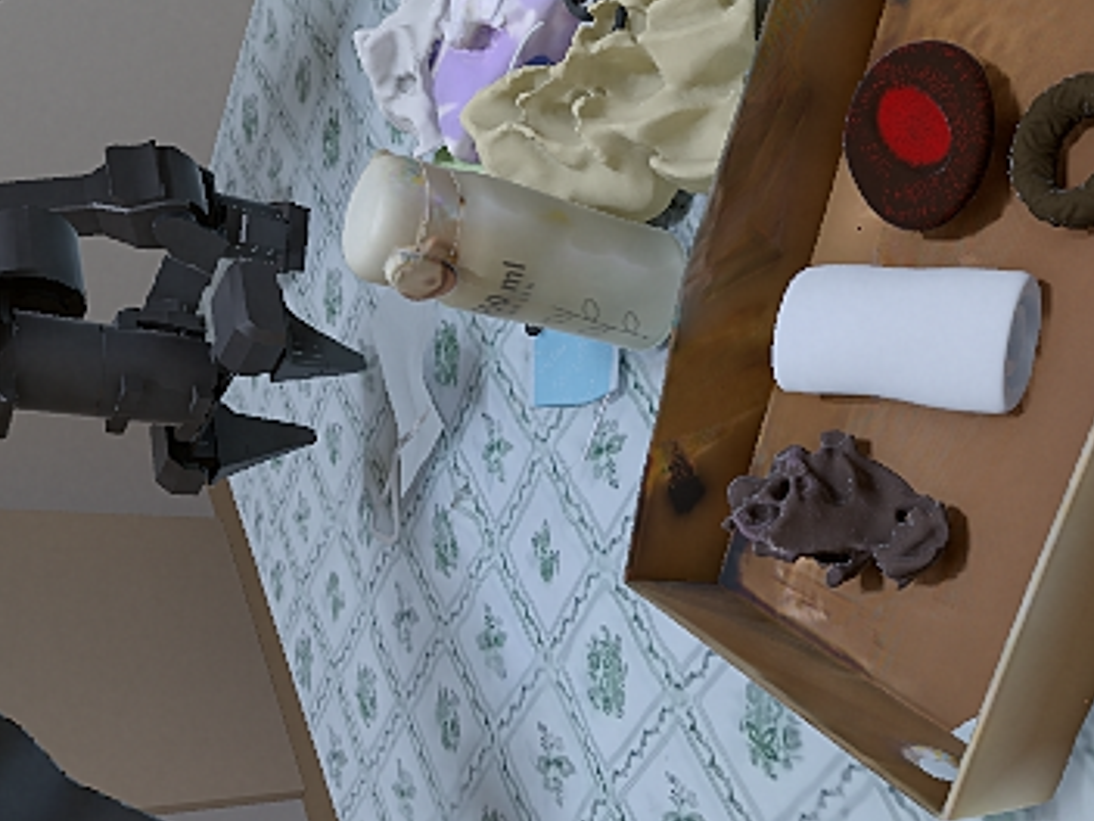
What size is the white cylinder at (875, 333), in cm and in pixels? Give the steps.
True size: about 11.2 cm
Endpoints: (777, 327), (1037, 344)
Apparent size = sqrt((1037 - 777)^2 + (344 - 327)^2) = 261 px
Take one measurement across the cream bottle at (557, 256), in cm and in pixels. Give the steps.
True size: about 6.3 cm
Endpoints: (541, 326), (570, 202)
Apparent size = sqrt((570 - 541)^2 + (326 - 202)^2) = 127 px
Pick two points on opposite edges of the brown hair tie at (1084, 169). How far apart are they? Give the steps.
True size: about 5.5 cm
Endpoints: (1084, 71), (1084, 230)
Apparent size = 230 - 71 = 159 px
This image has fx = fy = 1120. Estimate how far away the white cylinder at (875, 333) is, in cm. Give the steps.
Depth = focal length * true size / apparent size = 1120 * 11.2 / 261 = 48.1 cm
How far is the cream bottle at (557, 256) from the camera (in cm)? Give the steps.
Depth = focal length * true size / apparent size = 1120 * 6.3 / 127 = 55.6 cm
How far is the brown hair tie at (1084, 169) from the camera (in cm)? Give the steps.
Depth = focal length * true size / apparent size = 1120 * 5.5 / 159 = 38.7 cm
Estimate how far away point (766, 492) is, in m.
0.476
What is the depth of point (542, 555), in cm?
71.2
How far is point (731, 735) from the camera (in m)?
0.569
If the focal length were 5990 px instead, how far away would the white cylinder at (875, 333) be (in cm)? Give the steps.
Depth = focal length * true size / apparent size = 5990 * 11.2 / 261 = 257.0 cm
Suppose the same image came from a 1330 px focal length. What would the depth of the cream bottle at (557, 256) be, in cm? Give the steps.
Depth = focal length * true size / apparent size = 1330 * 6.3 / 127 = 66.0 cm
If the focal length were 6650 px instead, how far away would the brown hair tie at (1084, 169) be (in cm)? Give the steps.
Depth = focal length * true size / apparent size = 6650 * 5.5 / 159 = 230.0 cm
